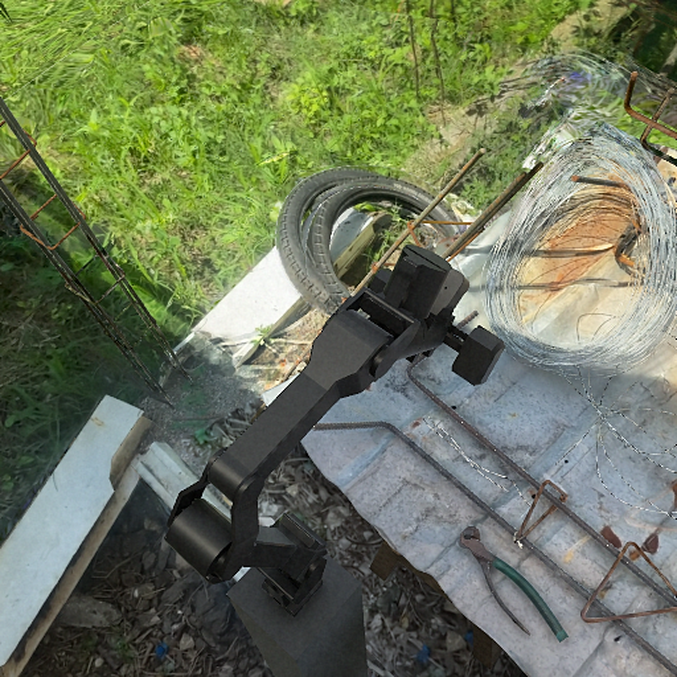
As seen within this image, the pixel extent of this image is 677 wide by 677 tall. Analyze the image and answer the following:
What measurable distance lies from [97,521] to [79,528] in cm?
6.8

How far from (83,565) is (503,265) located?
1.354 m

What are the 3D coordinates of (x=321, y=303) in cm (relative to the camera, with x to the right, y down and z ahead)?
(-4.8, -10.2, 220.0)

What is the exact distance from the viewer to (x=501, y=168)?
2.570 metres

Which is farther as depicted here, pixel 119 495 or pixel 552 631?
pixel 119 495

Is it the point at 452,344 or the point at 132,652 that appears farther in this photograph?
the point at 132,652

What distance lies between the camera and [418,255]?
80.6 cm

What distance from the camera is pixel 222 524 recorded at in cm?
75.4

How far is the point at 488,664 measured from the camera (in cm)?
183.6

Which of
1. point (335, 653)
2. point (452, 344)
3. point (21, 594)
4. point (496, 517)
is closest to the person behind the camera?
point (452, 344)

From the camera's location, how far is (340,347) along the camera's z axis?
76.4cm

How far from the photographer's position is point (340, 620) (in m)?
1.130

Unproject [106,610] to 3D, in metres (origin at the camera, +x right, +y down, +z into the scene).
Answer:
(-0.609, 0.713, 1.979)

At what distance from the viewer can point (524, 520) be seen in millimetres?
1084

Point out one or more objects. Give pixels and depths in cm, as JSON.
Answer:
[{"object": "white board", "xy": [81, 487], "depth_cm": 201.9}, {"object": "grey rebar", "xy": [406, 440], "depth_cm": 120.1}, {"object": "silver tie wire coil", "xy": [574, 353], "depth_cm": 126.2}, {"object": "green handled end cutting pliers", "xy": [477, 553], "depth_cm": 108.7}, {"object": "black tire", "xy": [393, 193], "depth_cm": 240.7}]

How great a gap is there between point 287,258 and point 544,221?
983 mm

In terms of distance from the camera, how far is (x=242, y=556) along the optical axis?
2.457ft

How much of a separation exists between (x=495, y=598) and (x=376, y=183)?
1.666 metres
